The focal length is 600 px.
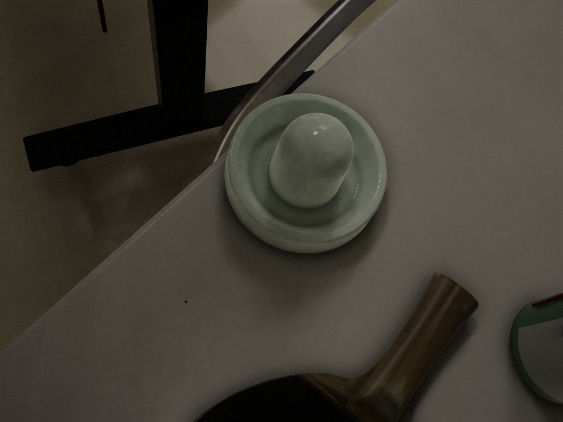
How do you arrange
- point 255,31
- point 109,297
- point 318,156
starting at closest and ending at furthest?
1. point 318,156
2. point 109,297
3. point 255,31

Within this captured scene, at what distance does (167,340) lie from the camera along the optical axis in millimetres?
347

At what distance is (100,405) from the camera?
33.2 centimetres

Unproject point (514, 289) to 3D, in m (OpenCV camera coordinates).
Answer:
(0.150, 0.050, 0.387)

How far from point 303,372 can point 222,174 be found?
0.132 m

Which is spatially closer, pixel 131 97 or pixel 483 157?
pixel 483 157

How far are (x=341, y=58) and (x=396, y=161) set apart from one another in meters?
0.084

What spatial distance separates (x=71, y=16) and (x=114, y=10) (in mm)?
96

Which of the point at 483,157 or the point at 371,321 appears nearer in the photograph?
the point at 371,321

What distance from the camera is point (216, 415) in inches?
12.82

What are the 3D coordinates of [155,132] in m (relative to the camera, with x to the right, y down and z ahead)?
(-0.253, -0.158, 1.210)

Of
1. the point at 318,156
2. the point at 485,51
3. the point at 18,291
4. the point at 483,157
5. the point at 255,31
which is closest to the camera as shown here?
the point at 318,156

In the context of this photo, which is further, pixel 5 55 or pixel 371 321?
pixel 5 55

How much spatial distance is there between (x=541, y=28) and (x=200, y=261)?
1.022 feet

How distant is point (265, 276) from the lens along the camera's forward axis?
0.367m

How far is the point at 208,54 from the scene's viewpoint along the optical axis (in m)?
1.395

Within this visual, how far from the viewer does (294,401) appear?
33.3 centimetres

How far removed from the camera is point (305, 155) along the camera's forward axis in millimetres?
329

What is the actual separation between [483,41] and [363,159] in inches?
5.72

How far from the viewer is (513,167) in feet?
1.362

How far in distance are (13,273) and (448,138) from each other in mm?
1015

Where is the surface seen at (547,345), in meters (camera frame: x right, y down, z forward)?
(0.147, 0.074, 0.332)

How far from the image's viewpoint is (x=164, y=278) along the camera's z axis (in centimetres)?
35.8
